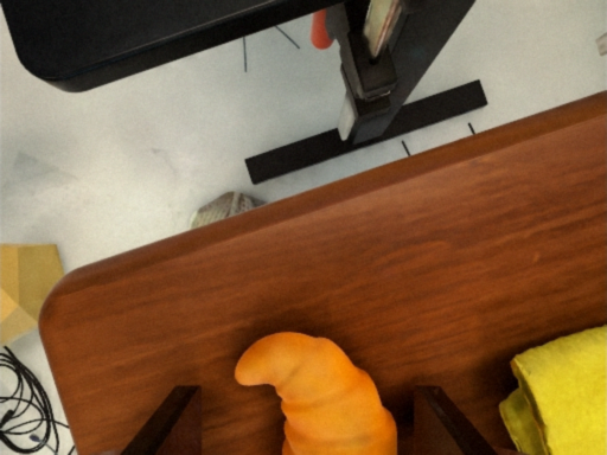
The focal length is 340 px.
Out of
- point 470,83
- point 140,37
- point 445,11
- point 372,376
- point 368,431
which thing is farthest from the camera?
point 470,83

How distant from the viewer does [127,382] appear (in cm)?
10.9

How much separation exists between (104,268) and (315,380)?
0.253 feet

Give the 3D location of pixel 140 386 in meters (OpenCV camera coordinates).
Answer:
(-0.051, 0.050, 0.109)

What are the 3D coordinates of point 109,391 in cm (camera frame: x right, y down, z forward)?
(-6.1, 5.2, 10.9)

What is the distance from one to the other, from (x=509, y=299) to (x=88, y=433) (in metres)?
0.139

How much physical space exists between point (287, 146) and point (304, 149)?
42mm

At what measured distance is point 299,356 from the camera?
93 millimetres

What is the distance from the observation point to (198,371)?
10.8 cm

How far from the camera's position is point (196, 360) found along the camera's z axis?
10.8cm

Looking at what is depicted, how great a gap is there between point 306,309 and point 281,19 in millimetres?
130

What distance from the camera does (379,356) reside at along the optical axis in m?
0.107

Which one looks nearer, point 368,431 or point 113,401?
point 368,431

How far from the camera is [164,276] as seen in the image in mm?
109

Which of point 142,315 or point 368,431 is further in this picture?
point 142,315

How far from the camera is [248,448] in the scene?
0.108 m

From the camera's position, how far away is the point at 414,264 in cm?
10.7
